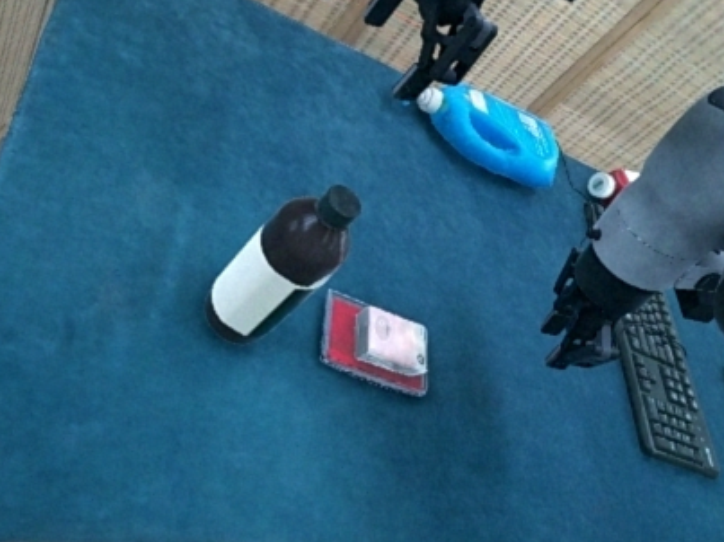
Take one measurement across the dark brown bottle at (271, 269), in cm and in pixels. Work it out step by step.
Physical span ≈ 6.6 cm
Edges: (246, 244), (303, 301)
Span in the image = sqrt((303 - 246)^2 + (301 - 244)^2) = 81 px
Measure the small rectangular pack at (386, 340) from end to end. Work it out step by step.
Physical span ≈ 7.8 cm
Edges: (355, 330), (425, 352)
Span in the image = sqrt((425 - 355)^2 + (352 - 330)^2) = 73 px
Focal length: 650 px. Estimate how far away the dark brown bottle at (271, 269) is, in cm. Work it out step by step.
Depth = focal length * physical span / span in the image = 650 * 6.6 / 81 = 53.0 cm
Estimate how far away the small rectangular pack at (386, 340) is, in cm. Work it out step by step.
Depth = focal length * physical span / span in the image = 650 * 7.8 / 73 = 69.5 cm
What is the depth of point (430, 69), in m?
0.534
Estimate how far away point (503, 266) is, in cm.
90.0
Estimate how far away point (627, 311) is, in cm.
61.3
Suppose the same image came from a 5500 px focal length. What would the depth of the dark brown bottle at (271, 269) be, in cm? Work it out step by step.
Depth = focal length * physical span / span in the image = 5500 * 6.6 / 81 = 448.1 cm
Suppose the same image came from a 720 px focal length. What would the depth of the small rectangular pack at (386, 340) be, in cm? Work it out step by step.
Depth = focal length * physical span / span in the image = 720 * 7.8 / 73 = 76.9 cm
